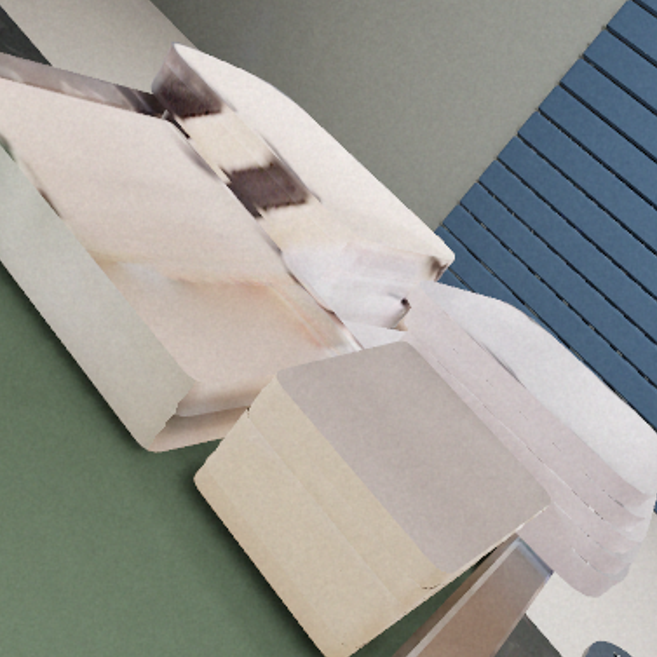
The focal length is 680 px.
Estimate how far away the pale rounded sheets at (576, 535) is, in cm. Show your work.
Actual size ≈ 4.3 cm
Edge pixels: (543, 520), (632, 562)
Size in the image = sqrt((632 - 543)^2 + (562 - 520)^2) = 98 px
Distance = focal length * actual size / size in the image = 680 * 4.3 / 98 = 29.8 cm
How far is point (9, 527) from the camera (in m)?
0.21
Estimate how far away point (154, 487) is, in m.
0.26
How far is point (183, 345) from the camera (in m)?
0.26
